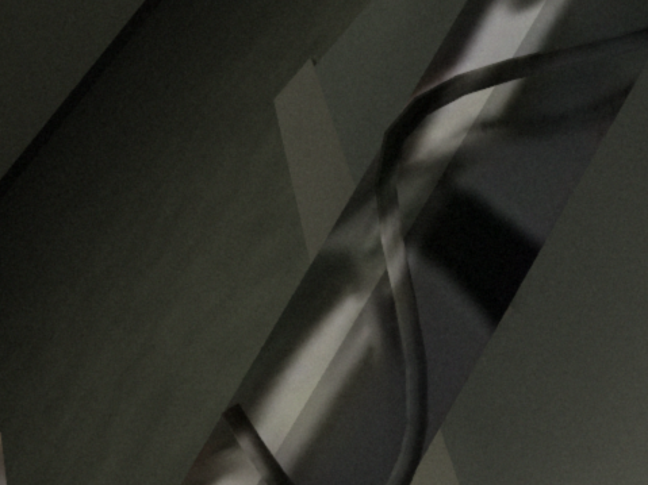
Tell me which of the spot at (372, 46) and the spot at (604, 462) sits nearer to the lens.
The spot at (604, 462).
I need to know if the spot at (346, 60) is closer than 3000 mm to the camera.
Yes.
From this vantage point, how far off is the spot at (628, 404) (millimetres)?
666 mm.
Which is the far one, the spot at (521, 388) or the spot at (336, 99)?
The spot at (336, 99).
